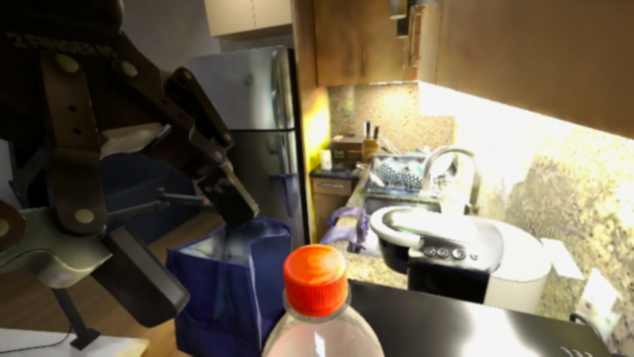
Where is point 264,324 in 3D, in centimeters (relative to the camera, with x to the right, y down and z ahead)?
(-17.0, 46.9, 79.7)

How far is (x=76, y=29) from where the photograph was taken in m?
0.106

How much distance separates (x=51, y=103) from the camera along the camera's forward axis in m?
0.081

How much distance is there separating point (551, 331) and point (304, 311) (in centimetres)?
36.7

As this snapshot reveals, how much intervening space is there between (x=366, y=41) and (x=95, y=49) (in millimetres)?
1764

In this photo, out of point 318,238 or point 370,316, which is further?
point 318,238

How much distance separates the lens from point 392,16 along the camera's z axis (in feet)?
0.566

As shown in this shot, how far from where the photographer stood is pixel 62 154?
0.079 m

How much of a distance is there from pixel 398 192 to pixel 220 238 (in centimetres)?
93.9

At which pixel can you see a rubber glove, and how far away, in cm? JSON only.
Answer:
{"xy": [363, 221], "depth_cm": 118.8}

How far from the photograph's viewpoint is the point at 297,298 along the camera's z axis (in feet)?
0.347

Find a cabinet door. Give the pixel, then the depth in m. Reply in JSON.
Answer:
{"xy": [340, 19], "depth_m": 1.618}

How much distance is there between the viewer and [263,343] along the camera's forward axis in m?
0.764

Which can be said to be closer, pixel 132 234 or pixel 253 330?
pixel 132 234

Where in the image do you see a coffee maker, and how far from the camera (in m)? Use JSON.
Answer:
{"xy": [460, 251], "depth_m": 0.426}

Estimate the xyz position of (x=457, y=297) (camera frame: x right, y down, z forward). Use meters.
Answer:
(0.244, 0.206, 0.432)

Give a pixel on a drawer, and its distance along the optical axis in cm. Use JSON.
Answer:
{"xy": [337, 187], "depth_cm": 179.6}

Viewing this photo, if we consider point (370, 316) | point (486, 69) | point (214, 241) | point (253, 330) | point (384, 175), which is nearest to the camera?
point (486, 69)

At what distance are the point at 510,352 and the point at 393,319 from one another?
126 millimetres

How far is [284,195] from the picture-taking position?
177.1cm

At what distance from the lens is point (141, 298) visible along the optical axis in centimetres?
8.9
